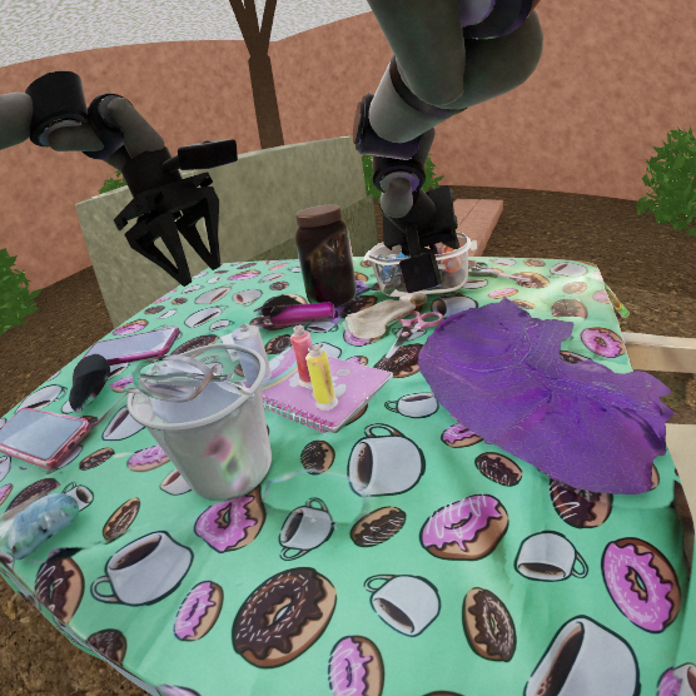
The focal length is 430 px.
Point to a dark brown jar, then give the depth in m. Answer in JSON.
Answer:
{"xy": [323, 273], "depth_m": 0.595}

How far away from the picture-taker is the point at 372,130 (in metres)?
0.365

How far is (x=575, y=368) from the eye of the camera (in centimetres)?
40.7

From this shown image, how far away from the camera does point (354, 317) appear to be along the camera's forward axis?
57.5 centimetres

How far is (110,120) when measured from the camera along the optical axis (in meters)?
0.335

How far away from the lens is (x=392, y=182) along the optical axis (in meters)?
0.429

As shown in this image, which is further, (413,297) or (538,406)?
(413,297)

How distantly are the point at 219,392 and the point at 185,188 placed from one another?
241 mm

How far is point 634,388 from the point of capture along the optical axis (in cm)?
36.1

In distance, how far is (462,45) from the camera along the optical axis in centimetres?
15.3

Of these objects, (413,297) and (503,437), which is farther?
(413,297)

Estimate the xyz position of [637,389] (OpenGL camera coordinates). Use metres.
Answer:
(0.288, -0.041, -0.358)

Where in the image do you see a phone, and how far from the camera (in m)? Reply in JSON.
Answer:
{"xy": [53, 436], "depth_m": 0.416}

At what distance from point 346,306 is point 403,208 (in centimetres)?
19.8

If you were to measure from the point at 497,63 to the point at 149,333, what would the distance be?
24.33 inches

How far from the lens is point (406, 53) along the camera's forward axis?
0.150 meters

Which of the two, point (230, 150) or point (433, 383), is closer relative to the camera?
point (230, 150)

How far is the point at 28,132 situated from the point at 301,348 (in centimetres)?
35.5

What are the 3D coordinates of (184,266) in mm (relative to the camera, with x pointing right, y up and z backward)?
(-165, 83, -406)
